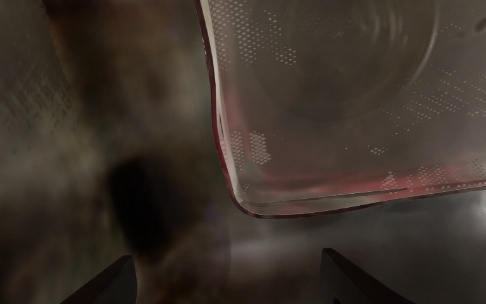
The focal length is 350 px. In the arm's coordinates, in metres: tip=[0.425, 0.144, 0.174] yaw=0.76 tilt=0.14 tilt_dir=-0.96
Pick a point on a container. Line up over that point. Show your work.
Container: pixel (357, 194)
Where the gripper would land: (230, 92)
Offset right in the picture: about 0.095 m
Offset up in the picture: about -0.081 m
Picture right, in the arm's axes = (cos(yaw), sin(yaw)) = (cos(0.76), sin(0.76)) = (0.725, 0.689)
Picture up, in the arm's axes = (-sin(yaw), cos(yaw)) = (-0.689, 0.725)
Move = offset right * picture right + offset up * picture up = 0.095 * (0.725, 0.689) + (-0.081) * (-0.689, 0.725) = (0.125, 0.007) m
New position = tip + move = (0.425, 0.144) + (0.125, 0.007) = (0.550, 0.151) m
Distance to move = sqrt(0.125^2 + 0.007^2) = 0.125 m
Lined up already (within 0.02 m)? 0.125 >= 0.02, so no
